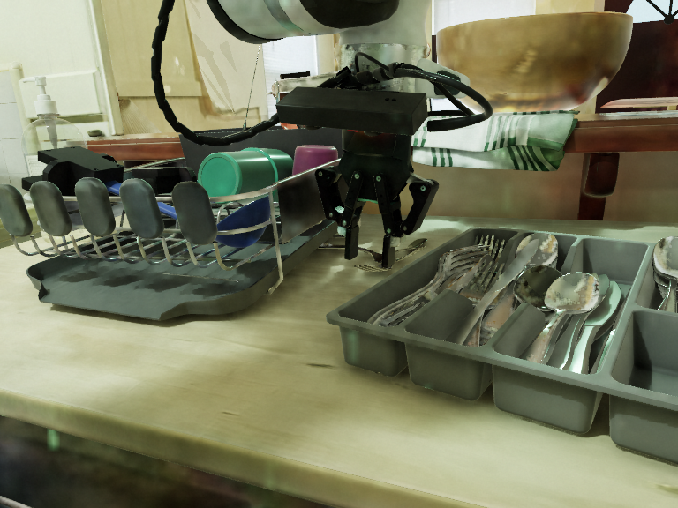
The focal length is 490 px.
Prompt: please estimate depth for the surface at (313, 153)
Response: 64.8 cm

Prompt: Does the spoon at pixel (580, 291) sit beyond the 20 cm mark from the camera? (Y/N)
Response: Y

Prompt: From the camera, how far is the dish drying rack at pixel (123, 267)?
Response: 62.0 cm

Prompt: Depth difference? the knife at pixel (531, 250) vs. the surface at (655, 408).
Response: 25.4 cm

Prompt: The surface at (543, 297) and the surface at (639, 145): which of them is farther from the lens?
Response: The surface at (639, 145)

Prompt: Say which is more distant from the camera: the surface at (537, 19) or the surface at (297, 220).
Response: The surface at (537, 19)

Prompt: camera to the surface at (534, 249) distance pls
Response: 50.6 cm

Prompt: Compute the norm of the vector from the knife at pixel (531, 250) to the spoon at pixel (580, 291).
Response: 8.5 cm

